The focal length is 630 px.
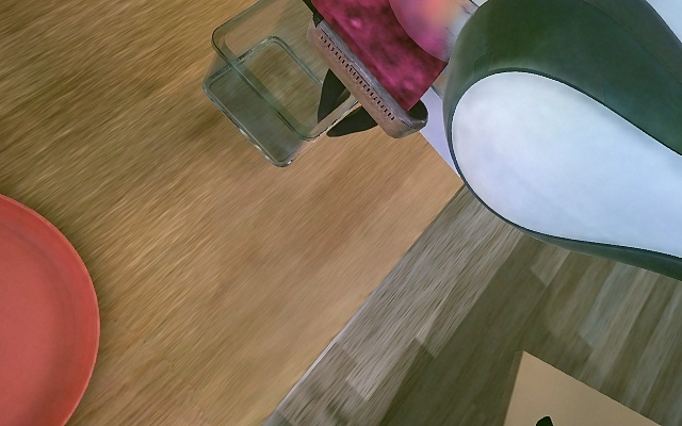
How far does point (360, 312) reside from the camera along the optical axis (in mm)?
1554

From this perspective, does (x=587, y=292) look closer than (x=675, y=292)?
Yes

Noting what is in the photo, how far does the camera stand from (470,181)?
0.24 m

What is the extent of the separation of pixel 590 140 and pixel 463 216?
1602 millimetres

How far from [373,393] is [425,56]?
49.75 inches

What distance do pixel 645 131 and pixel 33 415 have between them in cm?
39.8

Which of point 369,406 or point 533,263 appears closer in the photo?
point 369,406

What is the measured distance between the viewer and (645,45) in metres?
0.18

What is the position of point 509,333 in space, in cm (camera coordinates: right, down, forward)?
(45.9, 32.9, 172.2)

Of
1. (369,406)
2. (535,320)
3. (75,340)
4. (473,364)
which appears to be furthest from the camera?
(535,320)

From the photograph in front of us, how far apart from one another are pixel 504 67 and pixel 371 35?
0.15 meters

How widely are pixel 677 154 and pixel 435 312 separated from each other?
149.3 centimetres

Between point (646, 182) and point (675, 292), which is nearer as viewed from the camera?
point (646, 182)

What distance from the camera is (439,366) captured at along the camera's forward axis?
1.60m

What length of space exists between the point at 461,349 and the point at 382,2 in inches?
55.36

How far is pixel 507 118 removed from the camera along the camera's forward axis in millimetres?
206

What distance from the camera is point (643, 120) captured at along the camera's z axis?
18.4 cm

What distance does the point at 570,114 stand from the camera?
0.634ft

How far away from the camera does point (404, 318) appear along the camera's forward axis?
1.60 metres

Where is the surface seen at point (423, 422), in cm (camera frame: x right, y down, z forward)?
(20.1, 50.9, 153.8)

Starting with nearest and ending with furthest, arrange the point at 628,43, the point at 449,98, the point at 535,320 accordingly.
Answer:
the point at 628,43, the point at 449,98, the point at 535,320

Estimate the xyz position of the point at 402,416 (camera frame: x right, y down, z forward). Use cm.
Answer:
(14.7, 49.0, 151.9)

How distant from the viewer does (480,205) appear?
5.939ft
